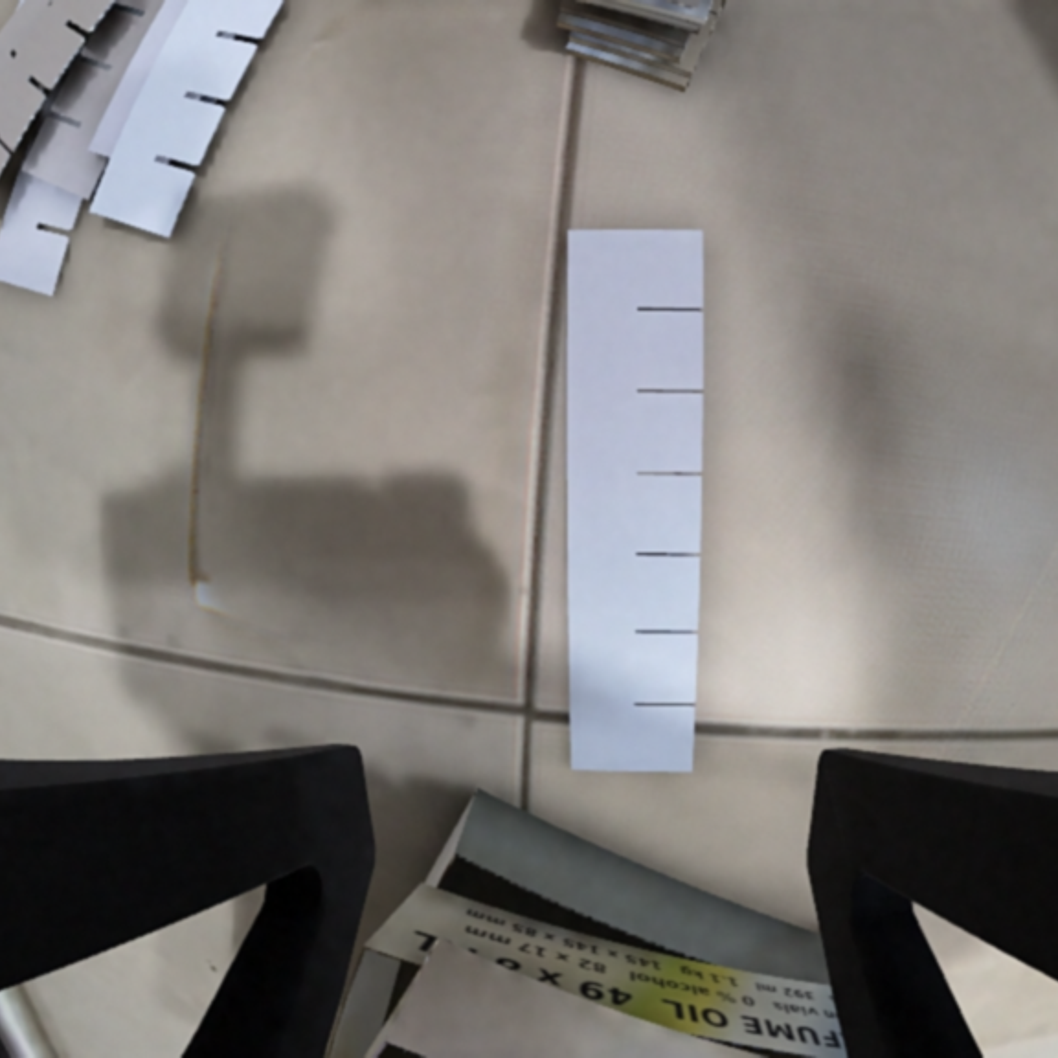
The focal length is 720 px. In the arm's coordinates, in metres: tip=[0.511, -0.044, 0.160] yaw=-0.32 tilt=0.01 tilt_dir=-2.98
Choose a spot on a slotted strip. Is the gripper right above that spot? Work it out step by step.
Slotted strip: at (199, 46)
Where the gripper would land: (610, 571)
Error right in the picture ≈ -0.118 m
Error up in the picture ≈ 0.153 m
Picture right, in the arm's axes = (cos(yaw), sin(yaw)) = (cos(-0.32), sin(-0.32)) = (0.949, -0.315)
Picture up, in the arm's axes = (-sin(yaw), cos(yaw)) = (0.315, 0.949)
Move = error right · picture right + error up · picture up = -0.118 · (0.949, -0.315) + 0.153 · (0.315, 0.949) = (-0.064, 0.182) m
Goal = tip + move = (0.511, -0.044) + (-0.064, 0.182) = (0.447, 0.138) m
Length of the move = √((-0.064)² + 0.182²) = 0.193 m
Lined up (within 0.02 m)? 0.193 ≥ 0.02, so no
